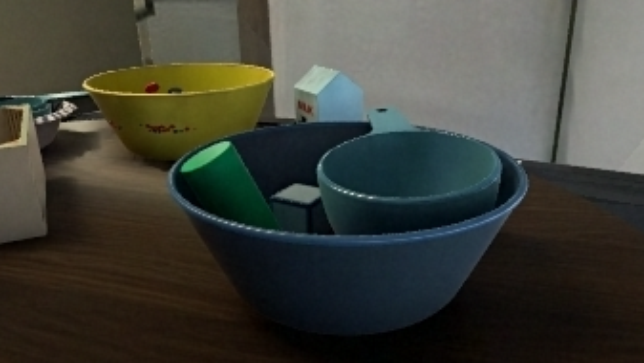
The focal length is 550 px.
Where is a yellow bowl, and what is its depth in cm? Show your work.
Position in the image: (239, 102)
Opposite edges: (101, 111), (261, 111)
Size in pixels = 261 - 101 = 160 px
Actual size ≈ 14.0 cm
Depth = focal length × actual size / size in pixels = 550 × 14.0 / 160 = 48.1 cm
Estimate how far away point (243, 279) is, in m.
0.241
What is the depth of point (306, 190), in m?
0.317
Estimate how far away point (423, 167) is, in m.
0.317
